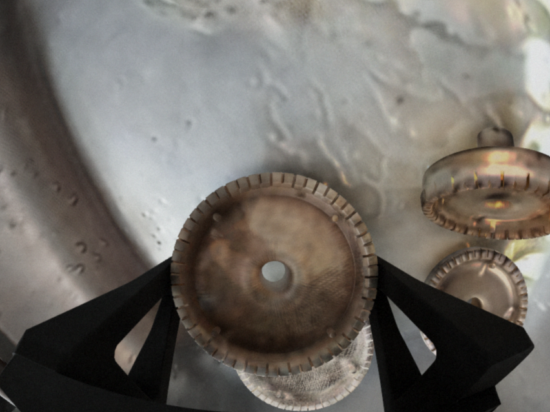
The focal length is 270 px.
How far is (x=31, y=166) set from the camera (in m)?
0.12

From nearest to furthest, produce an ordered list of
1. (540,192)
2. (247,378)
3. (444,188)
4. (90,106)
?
(540,192) < (444,188) < (90,106) < (247,378)

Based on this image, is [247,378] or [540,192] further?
[247,378]

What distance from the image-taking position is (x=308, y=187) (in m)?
0.10

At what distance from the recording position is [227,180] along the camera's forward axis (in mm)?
129

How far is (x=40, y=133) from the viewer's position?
11.3 cm

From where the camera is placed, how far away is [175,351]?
7.81 inches

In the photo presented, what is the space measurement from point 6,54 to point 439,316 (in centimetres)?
24.0

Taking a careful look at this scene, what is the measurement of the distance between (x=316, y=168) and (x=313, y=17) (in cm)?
6.7

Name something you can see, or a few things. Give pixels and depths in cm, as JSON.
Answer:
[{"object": "brown notched disc", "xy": [258, 204], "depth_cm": 10.5}]

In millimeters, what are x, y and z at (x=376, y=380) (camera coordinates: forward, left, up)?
(161, -76, -130)

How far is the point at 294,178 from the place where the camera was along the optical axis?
0.10 metres

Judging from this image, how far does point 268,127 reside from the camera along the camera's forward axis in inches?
4.52

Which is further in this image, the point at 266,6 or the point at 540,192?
the point at 266,6

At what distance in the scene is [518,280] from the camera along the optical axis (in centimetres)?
9.8

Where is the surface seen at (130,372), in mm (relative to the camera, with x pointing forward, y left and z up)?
(79, 55, -64)

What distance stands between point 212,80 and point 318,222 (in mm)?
76

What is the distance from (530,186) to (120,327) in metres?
0.12
